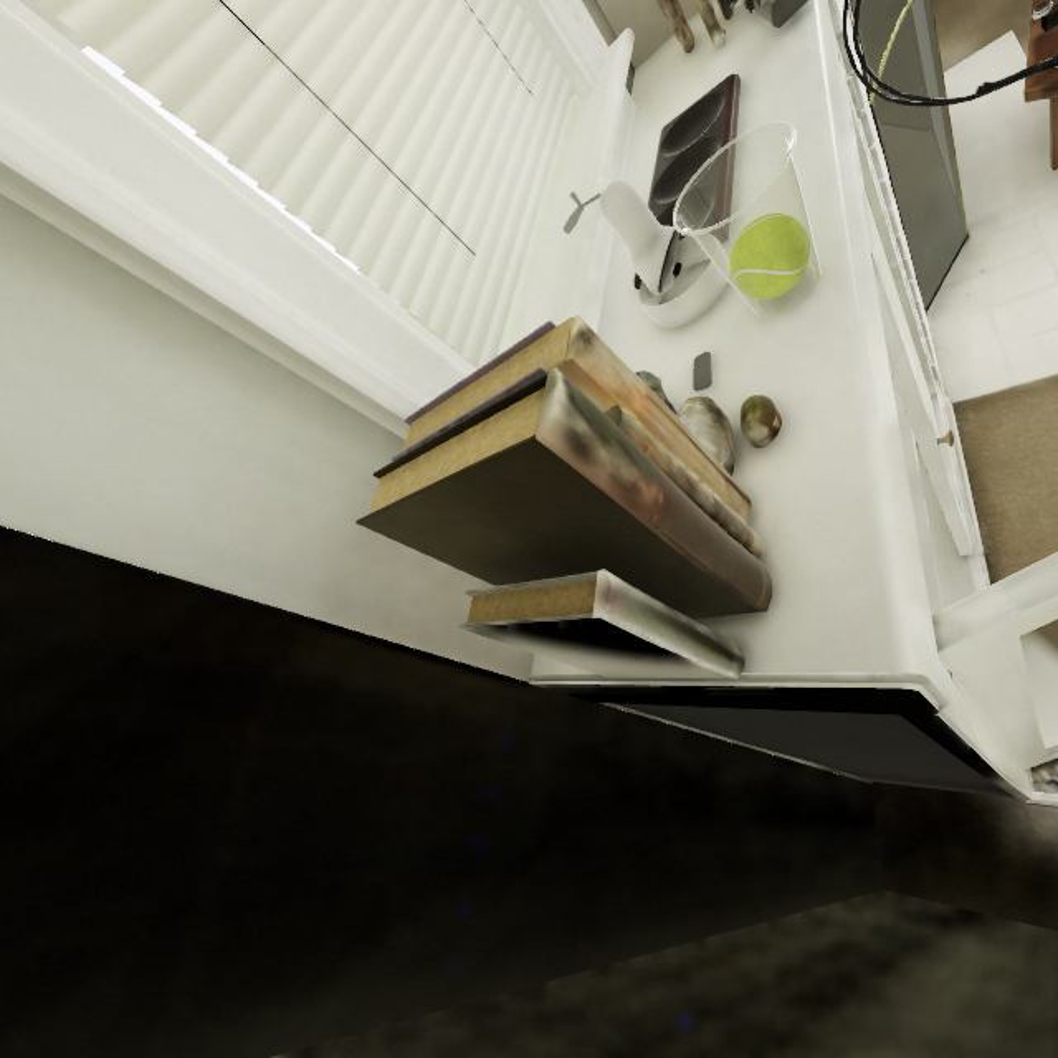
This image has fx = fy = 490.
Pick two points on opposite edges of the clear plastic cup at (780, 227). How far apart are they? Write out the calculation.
Actual size ≈ 12.0 cm
Endpoints: (712, 155), (819, 267)
Apparent size = sqrt((819 - 712)^2 + (267 - 155)^2) = 155 px
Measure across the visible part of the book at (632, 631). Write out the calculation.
Actual size ≈ 16.2 cm
Endpoints: (496, 586), (743, 669)
Apparent size = sqrt((743 - 496)^2 + (669 - 586)^2) = 261 px
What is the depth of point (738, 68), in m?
0.648
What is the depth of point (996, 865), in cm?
102.7
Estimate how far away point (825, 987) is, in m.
0.469
